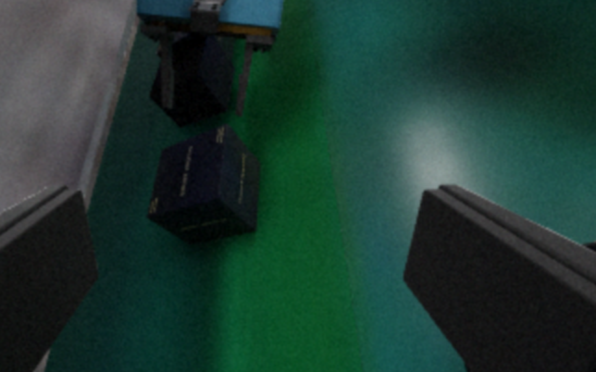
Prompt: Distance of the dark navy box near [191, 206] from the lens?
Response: Roughly 12.4 inches.

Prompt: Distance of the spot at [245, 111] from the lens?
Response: Roughly 18.8 inches.

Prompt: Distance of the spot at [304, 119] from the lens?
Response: Roughly 16.6 inches.

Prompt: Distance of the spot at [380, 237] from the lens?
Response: Roughly 12.1 inches.

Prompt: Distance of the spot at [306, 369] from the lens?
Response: Roughly 10.5 inches.

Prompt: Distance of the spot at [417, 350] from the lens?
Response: Roughly 9.9 inches.

